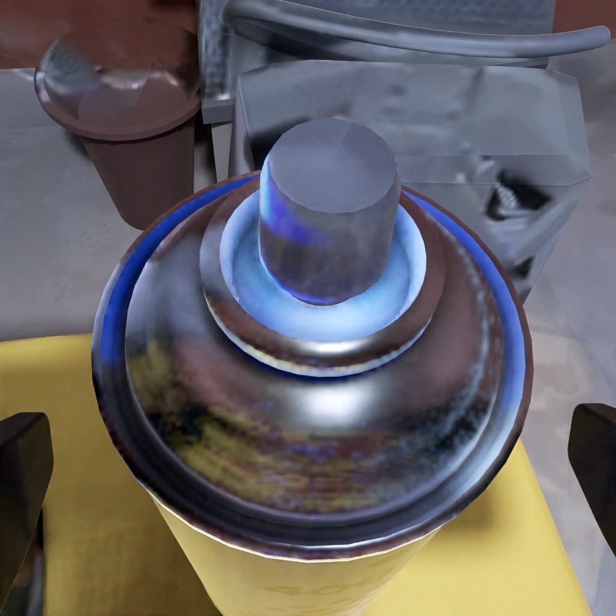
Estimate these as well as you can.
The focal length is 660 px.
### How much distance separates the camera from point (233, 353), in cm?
It's 8.5 cm away.

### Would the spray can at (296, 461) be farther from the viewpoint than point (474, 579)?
no

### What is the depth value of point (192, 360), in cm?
Roughly 8.6 cm.

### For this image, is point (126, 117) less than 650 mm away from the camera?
no

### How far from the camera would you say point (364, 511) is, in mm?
I'd estimate 89 mm.

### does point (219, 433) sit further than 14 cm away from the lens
no

